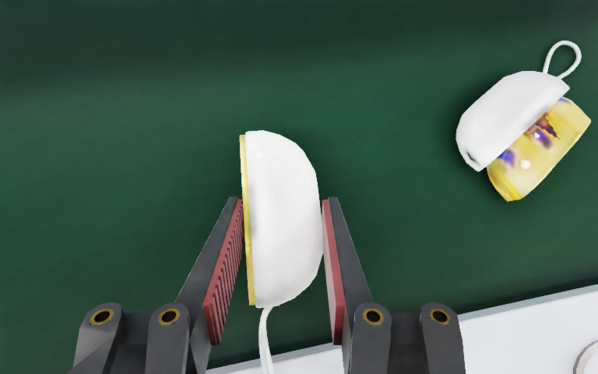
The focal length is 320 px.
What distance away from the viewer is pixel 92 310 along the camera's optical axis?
0.311 feet

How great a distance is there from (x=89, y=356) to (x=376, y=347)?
0.075m

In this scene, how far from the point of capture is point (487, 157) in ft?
0.686

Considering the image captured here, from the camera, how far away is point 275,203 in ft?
0.520

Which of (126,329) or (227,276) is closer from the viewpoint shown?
(126,329)

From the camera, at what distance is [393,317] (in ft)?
0.323

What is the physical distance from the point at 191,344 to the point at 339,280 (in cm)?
5.2

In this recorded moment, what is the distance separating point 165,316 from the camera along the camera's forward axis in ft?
0.310

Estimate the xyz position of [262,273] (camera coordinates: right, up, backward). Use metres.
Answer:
(-0.017, -0.041, -0.151)

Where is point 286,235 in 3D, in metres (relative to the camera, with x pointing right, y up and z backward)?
(-0.006, -0.024, -0.156)

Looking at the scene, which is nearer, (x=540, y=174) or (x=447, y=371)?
(x=447, y=371)

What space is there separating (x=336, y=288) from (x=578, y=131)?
0.224 m

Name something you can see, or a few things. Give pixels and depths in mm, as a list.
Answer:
- white casing (289, 250): 154 mm

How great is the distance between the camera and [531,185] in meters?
0.210

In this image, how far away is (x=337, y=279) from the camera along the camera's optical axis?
4.50 inches

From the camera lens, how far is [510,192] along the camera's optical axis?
0.703 feet

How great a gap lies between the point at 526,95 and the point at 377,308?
0.678ft
